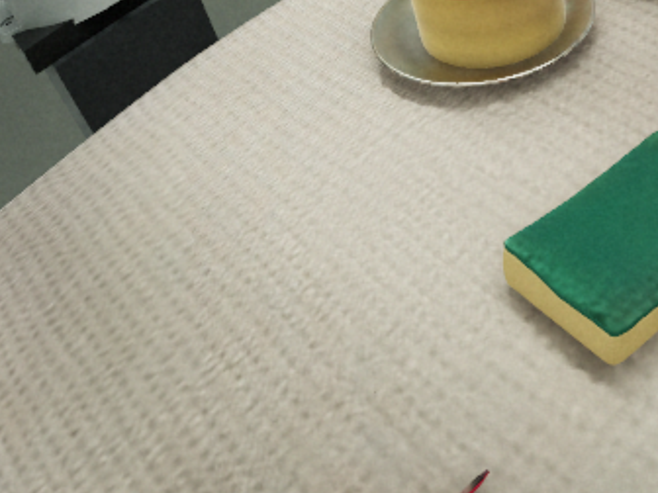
Given point (531, 51) and point (621, 196), the farther one from the lens is point (531, 51).
The picture puts the yellow tape seen at (496, 20) at a depth of 392 millimetres.
The picture puts point (590, 298) at a depth of 273 millimetres.
